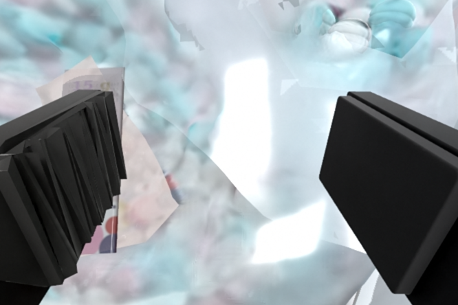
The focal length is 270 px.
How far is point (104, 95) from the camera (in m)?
0.073
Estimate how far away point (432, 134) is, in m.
0.047
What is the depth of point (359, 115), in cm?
6.4
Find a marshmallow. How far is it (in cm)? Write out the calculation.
Location: (356, 32)
Edge pixels: (334, 23), (371, 35)
Apparent size = √((371 - 334)² + (35 - 23)²) = 39 px
Real size ≈ 2.4 cm
Distance = focal length · real size / apparent size = 270 · 2.4 / 39 = 16.6 cm
